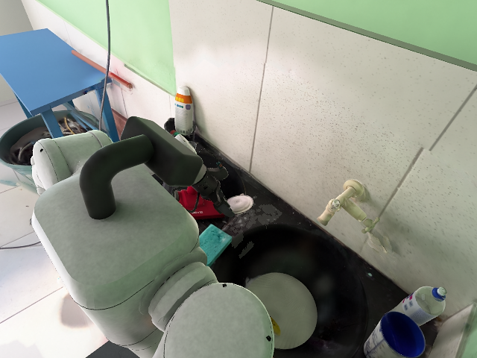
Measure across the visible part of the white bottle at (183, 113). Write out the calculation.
Physical size ≈ 21.1 cm
Opposite edges: (183, 86), (183, 134)
Size in the image = 134 - 86 = 48 px
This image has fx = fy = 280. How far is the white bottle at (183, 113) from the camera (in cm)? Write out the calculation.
Distance from the camera = focal length · physical size / size in the image = 280 · 21.1 / 48 = 123.1 cm
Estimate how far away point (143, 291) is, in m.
0.338
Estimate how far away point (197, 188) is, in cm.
84.5
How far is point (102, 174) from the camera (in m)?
0.315
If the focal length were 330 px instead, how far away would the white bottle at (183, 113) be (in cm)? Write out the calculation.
Distance from the camera = focal length · physical size / size in the image = 330 · 21.1 / 48 = 145.1 cm
